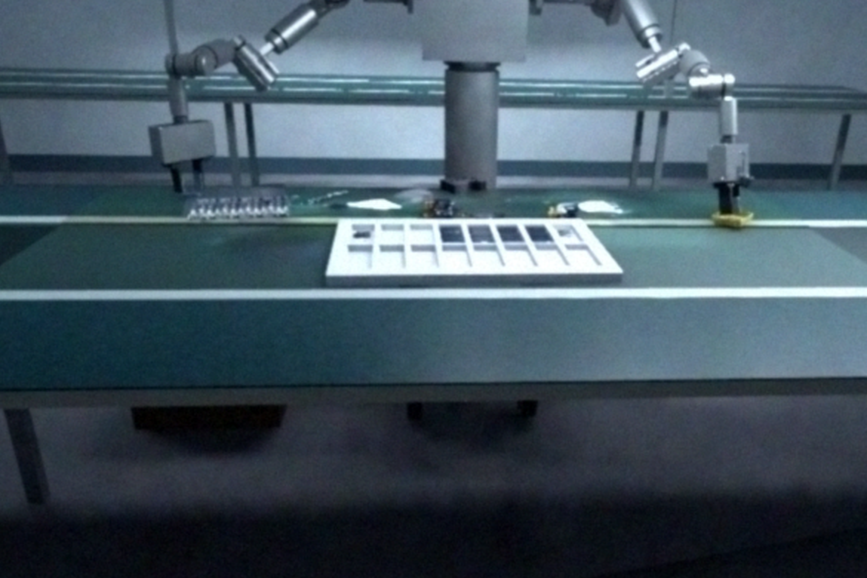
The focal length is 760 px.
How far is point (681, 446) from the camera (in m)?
2.267
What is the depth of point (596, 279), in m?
1.417
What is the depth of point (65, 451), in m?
2.150
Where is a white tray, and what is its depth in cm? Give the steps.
Pixel: (525, 263)
Edges: (332, 252), (607, 252)
Size in pixels = 607 - 332 = 275 px
Physical size ≈ 54.2 cm
Distance from the camera = focal length · physical size / size in pixels = 760 · 54.2 / 275 = 149.8 cm
